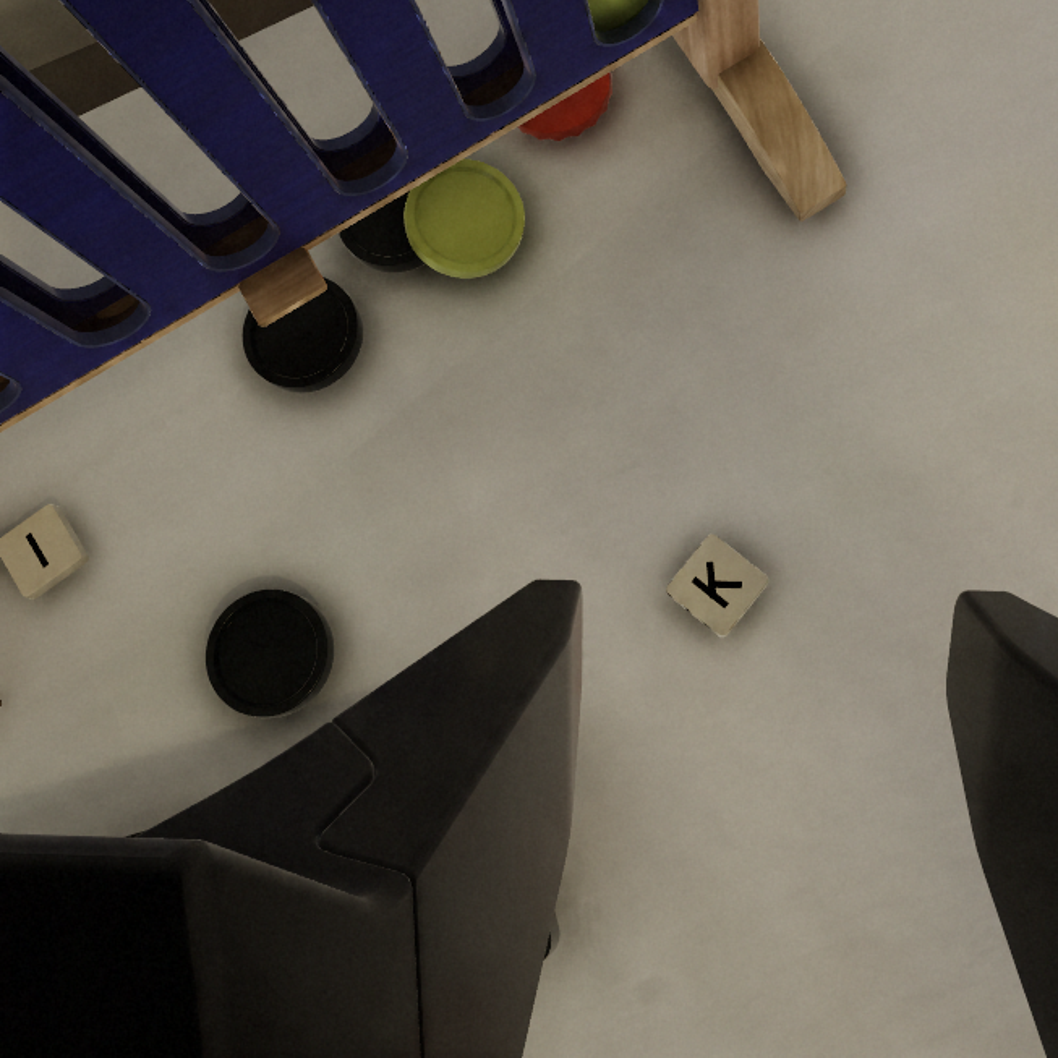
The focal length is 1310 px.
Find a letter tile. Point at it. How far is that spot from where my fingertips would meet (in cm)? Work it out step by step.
Where the fingertips would meet: at (764, 645), depth ≈ 11.2 cm
Letter tile: at (46, 545), depth ≈ 35.4 cm
Forward = object depth - fingertip depth = 35.4 - 11.2 = 24.2 cm
Right of the fingertips ≈ -16.8 cm
Down from the fingertips ≈ 1.2 cm
Distance = √(forward² + right² + down²) = √(24.2² + (-16.8)² + 1.2²) = 29.5 cm
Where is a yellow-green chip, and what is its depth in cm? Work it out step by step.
Position in the image: (477, 240)
Edges: (414, 252), (518, 191)
Size in the image = √((518 - 414)² + (252 - 191)²) = 121 px
Physical size ≈ 3.3 cm
Depth = focal length × physical size / size in the image = 1310 × 3.3 / 121 = 35.7 cm
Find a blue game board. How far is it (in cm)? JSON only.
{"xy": [166, 255], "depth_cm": 28.8}
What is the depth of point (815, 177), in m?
0.35
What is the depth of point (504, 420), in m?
0.35
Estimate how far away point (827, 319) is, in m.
0.35
